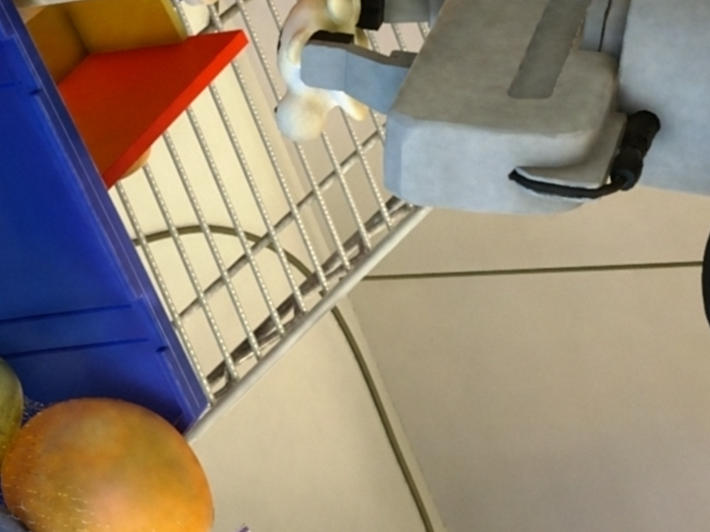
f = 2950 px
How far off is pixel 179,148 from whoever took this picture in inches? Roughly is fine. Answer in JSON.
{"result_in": 95}
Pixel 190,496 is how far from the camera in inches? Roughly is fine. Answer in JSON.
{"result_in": 45}
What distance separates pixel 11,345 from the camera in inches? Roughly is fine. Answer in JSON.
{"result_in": 47}
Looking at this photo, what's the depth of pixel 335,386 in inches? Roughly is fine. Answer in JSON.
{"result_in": 101}
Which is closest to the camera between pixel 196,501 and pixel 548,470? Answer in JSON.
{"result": "pixel 196,501"}
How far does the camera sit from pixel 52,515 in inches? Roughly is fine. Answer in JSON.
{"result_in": 45}
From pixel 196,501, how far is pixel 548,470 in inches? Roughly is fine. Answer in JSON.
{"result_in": 56}
